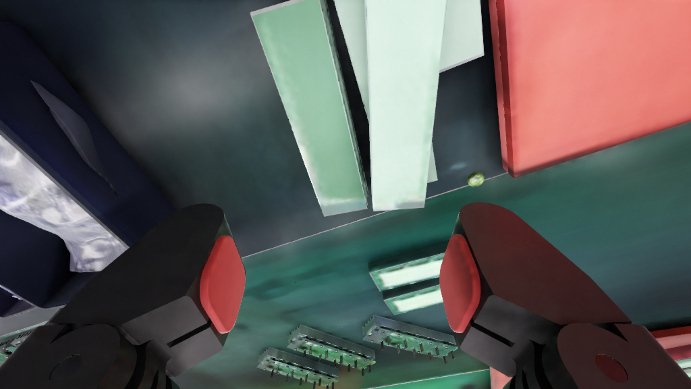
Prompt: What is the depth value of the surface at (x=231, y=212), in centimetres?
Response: about 28.5 cm

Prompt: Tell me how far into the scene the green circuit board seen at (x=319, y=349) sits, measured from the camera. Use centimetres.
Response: about 43.2 cm

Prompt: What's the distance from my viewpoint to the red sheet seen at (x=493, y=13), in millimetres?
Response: about 176 mm

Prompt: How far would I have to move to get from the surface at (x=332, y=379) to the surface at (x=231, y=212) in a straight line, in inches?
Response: about 16.7 in

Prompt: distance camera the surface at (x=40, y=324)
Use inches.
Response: about 16.8 in

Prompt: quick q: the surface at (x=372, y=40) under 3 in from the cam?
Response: no

